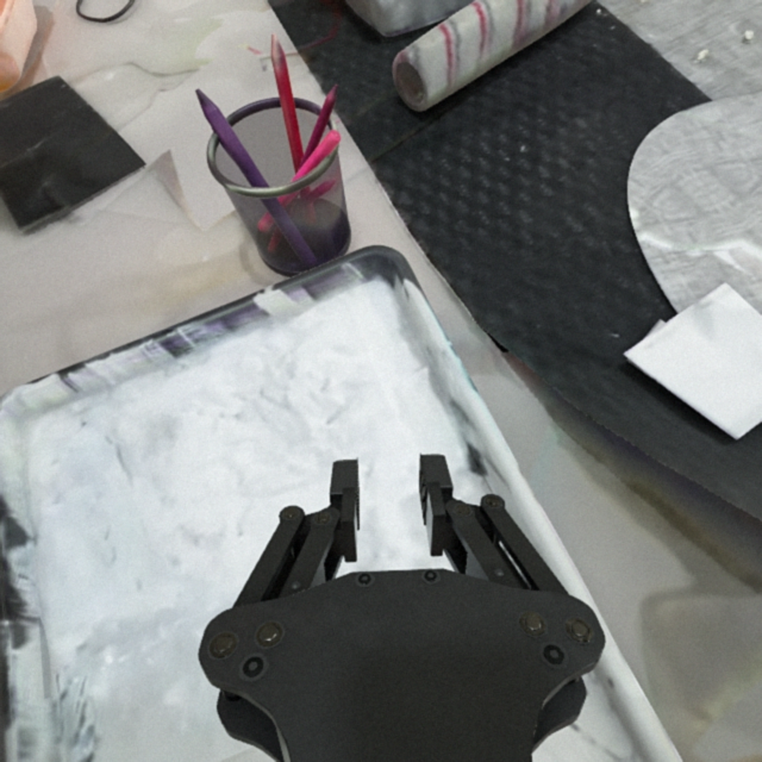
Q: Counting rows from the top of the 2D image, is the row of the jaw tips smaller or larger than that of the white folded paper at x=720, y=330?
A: larger
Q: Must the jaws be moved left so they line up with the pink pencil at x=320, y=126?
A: yep
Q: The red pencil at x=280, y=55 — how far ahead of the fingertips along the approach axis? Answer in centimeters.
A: approximately 25.1 cm
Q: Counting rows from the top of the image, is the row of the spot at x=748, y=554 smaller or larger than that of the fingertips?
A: larger
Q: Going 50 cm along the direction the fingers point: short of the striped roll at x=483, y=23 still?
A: nope
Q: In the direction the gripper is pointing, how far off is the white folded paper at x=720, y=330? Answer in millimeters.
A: approximately 164 mm
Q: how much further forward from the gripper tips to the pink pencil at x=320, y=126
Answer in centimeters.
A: approximately 24.3 cm
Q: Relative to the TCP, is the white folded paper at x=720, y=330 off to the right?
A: yep
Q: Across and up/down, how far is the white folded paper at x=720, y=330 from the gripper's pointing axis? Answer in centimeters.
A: 23.6 cm right; 2.4 cm down
